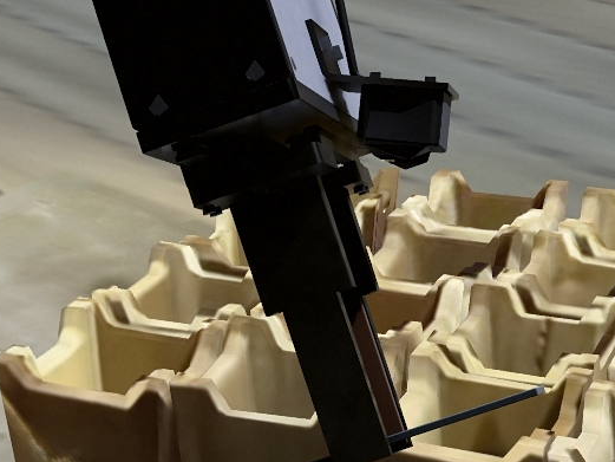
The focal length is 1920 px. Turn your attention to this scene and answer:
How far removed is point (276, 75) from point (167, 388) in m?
0.534

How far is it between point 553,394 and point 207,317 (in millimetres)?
208

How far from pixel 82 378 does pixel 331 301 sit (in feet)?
1.921

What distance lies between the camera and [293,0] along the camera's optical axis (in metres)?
0.542

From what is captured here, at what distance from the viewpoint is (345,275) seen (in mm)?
532

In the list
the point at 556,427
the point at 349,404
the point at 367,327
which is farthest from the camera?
the point at 556,427

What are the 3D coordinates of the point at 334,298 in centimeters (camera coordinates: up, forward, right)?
(-1.9, 53.2, 0.8)

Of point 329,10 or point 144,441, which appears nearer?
point 329,10

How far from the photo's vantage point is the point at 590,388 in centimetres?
98.5

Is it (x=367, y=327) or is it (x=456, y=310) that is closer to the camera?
(x=367, y=327)

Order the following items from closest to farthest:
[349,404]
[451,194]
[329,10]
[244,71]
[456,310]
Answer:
[244,71], [349,404], [329,10], [456,310], [451,194]

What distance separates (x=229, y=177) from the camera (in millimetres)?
519

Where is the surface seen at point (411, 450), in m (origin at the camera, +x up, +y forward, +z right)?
(-0.108, 0.949, 0.051)

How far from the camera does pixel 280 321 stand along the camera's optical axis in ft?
3.553

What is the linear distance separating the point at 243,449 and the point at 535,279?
0.232 m

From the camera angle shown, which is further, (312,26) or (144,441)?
(144,441)

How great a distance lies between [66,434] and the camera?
103.2cm

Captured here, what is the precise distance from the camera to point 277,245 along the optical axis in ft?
1.756

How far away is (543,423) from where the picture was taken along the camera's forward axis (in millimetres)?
1013

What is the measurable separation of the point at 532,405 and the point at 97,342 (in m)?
0.256

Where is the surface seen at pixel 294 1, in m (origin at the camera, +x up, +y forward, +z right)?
(0.065, 0.543, -0.004)

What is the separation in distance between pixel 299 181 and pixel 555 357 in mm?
604

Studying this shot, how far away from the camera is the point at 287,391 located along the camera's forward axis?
1.067m
